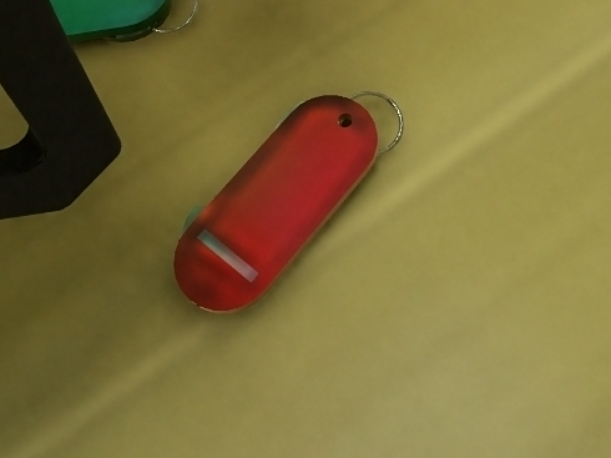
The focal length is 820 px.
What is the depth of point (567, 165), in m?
0.188
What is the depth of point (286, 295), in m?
0.178
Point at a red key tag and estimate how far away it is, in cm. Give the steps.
Pixel: (206, 262)
Edge pixels: (246, 161), (321, 226)
Apparent size = √((321 − 246)² + (226 − 161)²) = 99 px
Actual size ≈ 2.3 cm
Depth = focal length × actual size / apparent size = 820 × 2.3 / 99 = 19.1 cm
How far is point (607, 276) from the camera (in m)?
0.174
